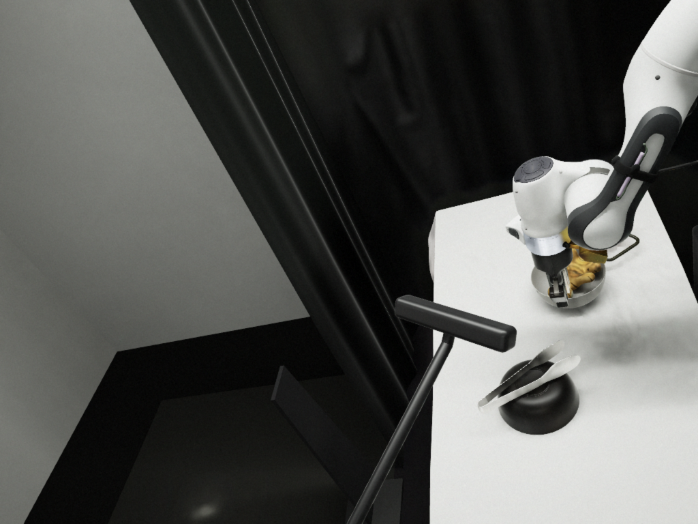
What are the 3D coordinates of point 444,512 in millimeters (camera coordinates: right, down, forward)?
(188, 491, 1153)

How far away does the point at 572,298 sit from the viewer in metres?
1.340

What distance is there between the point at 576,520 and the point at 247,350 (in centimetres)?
208.9

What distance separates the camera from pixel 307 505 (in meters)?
2.150

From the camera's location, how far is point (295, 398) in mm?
1663

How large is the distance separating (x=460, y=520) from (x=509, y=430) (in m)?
0.215

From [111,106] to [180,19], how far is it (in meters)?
1.119

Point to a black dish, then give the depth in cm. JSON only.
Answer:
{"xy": [556, 396], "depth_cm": 117.9}

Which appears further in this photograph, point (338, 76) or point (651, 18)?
point (338, 76)

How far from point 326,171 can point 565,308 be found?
89.2cm

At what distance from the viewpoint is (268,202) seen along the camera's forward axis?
60.59 inches

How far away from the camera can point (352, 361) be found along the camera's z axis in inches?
73.62

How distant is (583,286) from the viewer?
1.432 metres

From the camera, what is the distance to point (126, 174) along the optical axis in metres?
2.488

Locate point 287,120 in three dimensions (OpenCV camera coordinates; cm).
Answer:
(-17.7, -40.7, 169.2)

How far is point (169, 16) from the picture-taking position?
1.268 meters

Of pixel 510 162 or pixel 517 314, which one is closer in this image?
pixel 517 314
